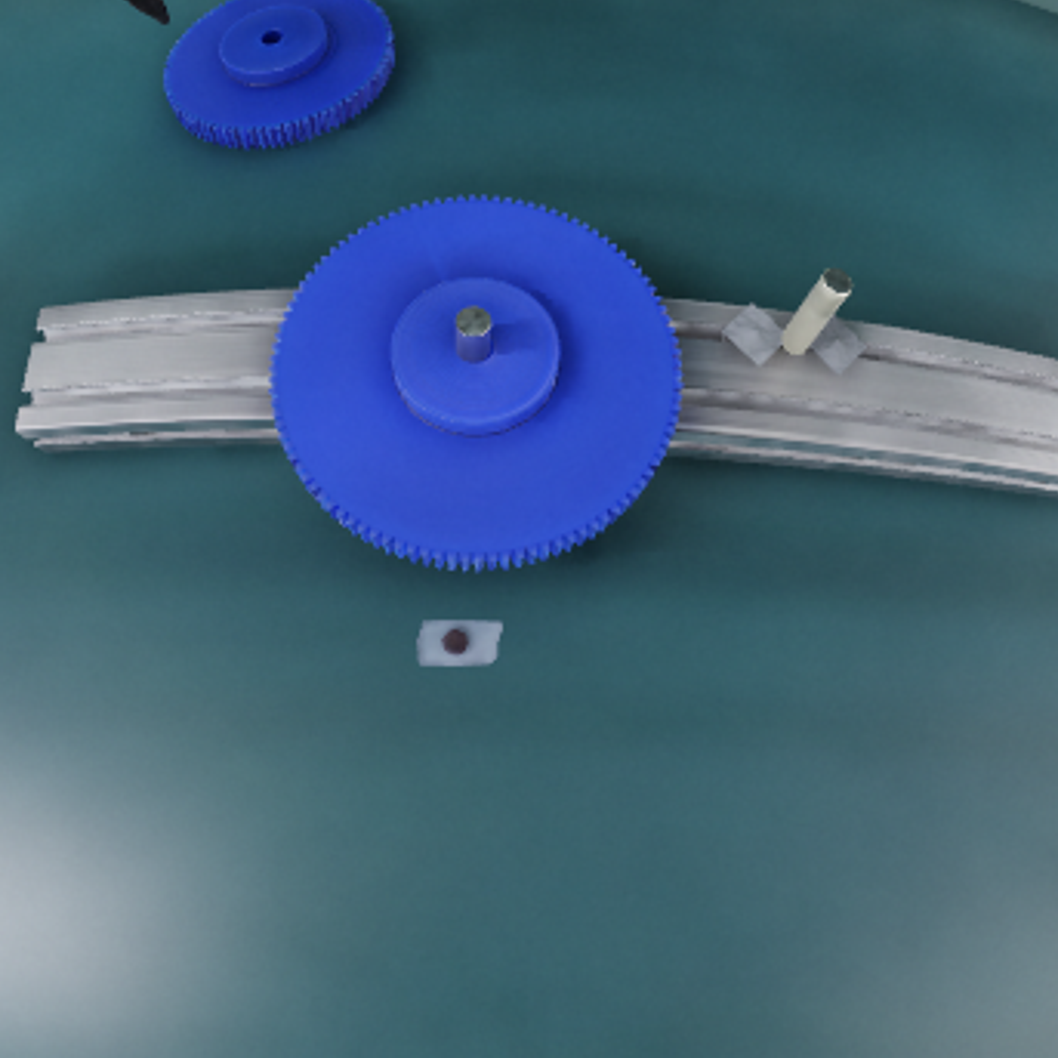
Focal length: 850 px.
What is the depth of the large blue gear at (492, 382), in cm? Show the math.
Physical size ≈ 15.0 cm
Endpoints: (271, 382), (681, 382)
Apparent size = 681 - 271 = 410 px
Distance from the camera = focal length × physical size / apparent size = 850 × 15.0 / 410 = 31.1 cm
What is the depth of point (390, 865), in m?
0.328
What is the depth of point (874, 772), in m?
0.328
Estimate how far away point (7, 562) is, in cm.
34.5
